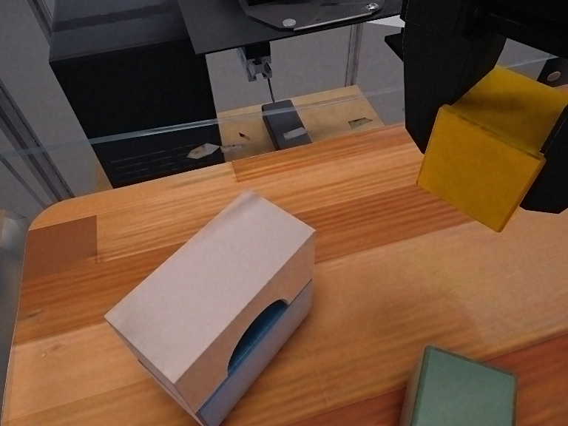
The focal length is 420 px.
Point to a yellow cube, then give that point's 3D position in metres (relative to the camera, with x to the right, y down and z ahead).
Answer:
[467, 174], at (0.050, -0.010, 0.114)

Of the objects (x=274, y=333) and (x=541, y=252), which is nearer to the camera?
(x=274, y=333)

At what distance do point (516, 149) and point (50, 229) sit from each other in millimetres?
206

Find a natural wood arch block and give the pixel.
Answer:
(225, 276)

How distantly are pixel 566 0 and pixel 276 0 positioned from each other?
0.884ft

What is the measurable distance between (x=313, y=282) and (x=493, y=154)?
103 millimetres

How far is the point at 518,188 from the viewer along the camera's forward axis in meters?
0.105

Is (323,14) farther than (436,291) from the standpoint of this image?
Yes

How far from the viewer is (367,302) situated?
0.182 metres

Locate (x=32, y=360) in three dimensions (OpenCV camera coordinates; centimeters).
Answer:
(-10.1, 5.9, 17.0)

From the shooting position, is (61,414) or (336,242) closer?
(61,414)

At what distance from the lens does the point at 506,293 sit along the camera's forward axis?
183mm

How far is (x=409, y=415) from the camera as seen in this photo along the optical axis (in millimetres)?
133

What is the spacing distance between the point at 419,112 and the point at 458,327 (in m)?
0.100

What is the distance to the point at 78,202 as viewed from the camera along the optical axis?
0.222 meters

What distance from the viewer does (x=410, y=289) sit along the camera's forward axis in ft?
0.608

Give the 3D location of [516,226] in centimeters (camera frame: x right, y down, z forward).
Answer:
(11.3, 0.7, 20.5)

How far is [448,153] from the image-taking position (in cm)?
11.5

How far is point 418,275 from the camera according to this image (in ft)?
0.622
